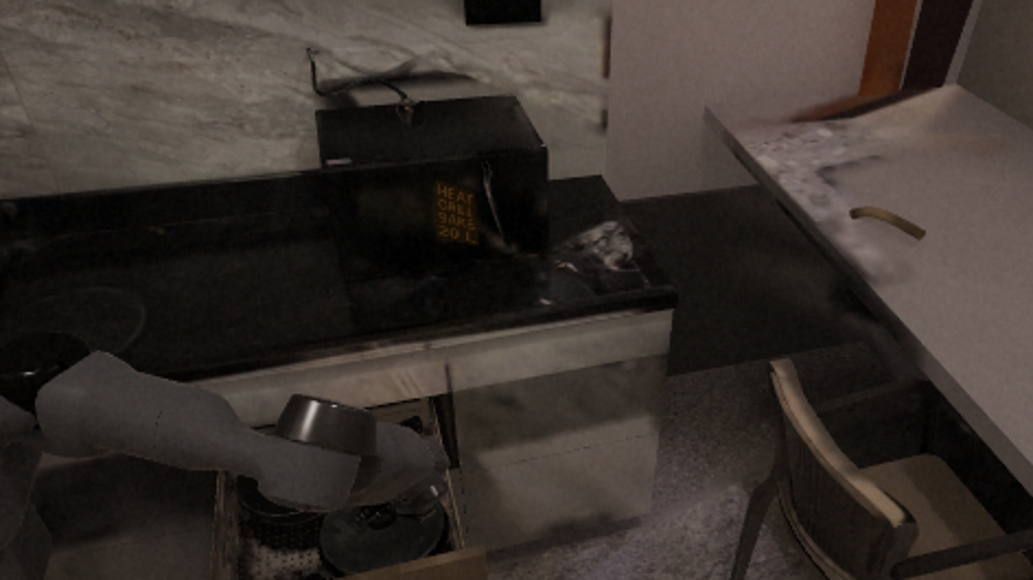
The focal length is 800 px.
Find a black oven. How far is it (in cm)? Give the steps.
Location: (445, 193)
Edges: (326, 194), (549, 163)
Span in pixels = sqrt((549 - 326)^2 + (194 - 163)^2) = 225 px
Physical span ≈ 43.4 cm
Distance from the camera = focal length * physical span / span in pixels = 800 * 43.4 / 225 = 154.3 cm
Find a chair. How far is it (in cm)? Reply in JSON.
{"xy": [872, 526], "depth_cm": 132.4}
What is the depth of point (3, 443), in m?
0.894
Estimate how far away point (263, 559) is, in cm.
150.0
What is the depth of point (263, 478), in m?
0.793
